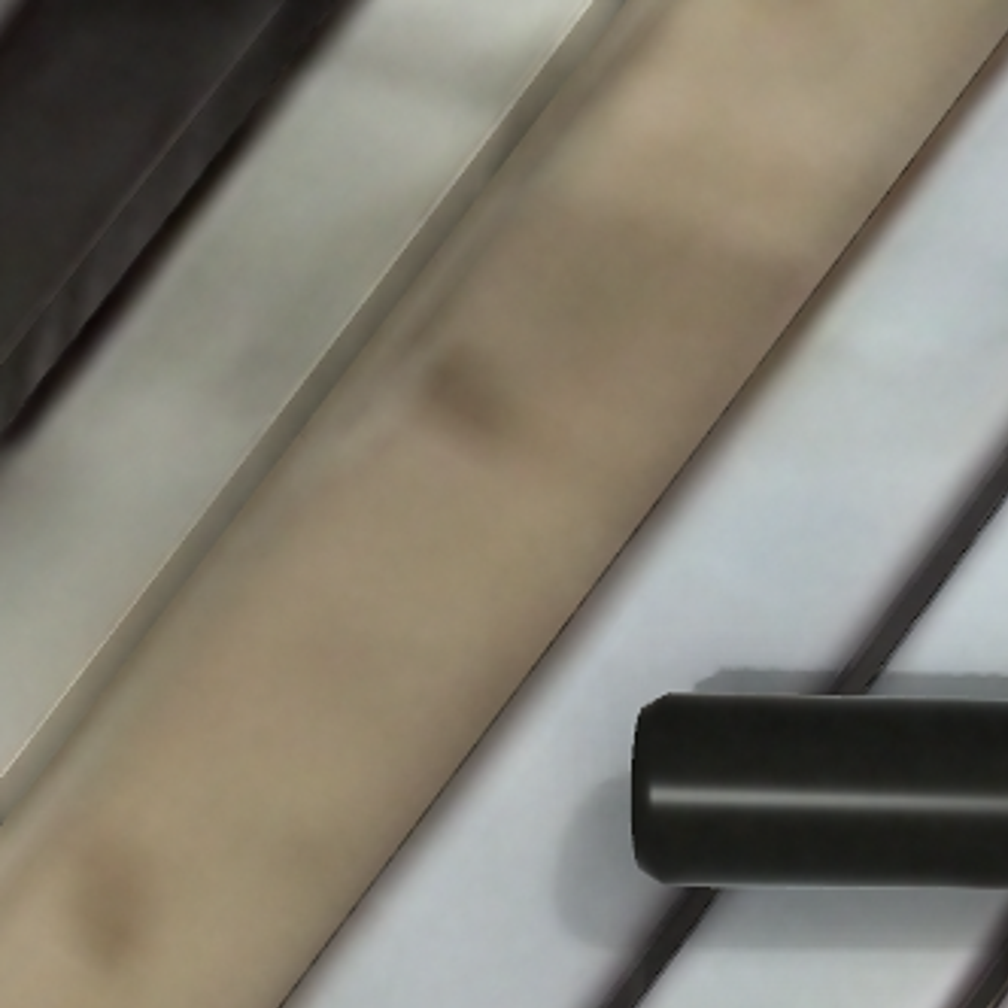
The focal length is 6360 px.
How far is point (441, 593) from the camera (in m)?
0.52
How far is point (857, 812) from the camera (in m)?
0.49
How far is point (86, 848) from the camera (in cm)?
51.7
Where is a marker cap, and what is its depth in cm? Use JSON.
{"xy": [967, 827], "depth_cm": 48.9}
